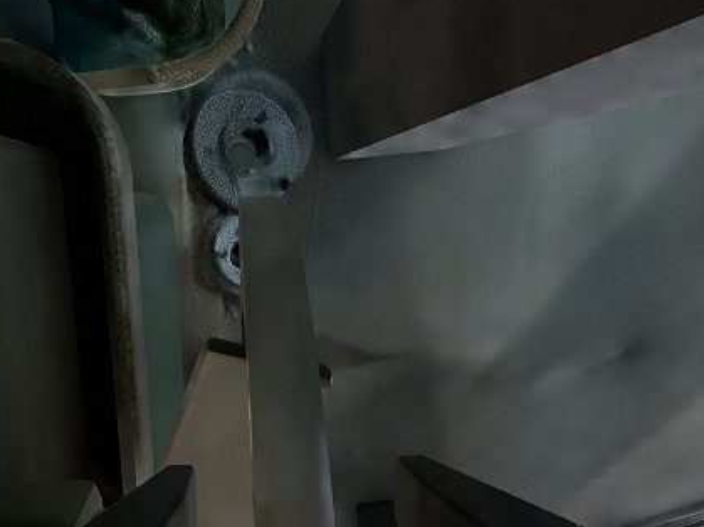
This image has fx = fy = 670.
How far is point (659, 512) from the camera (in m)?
0.98
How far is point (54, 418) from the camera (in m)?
0.30
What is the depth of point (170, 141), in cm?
80.6
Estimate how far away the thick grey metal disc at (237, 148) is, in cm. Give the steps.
Real size ≈ 13.0 cm
Edges: (185, 167), (295, 129)
Size in the image = √((295 − 185)² + (167 − 129)²) = 116 px
Depth = focal length × real size / size in the image = 670 × 13.0 / 116 = 75.1 cm
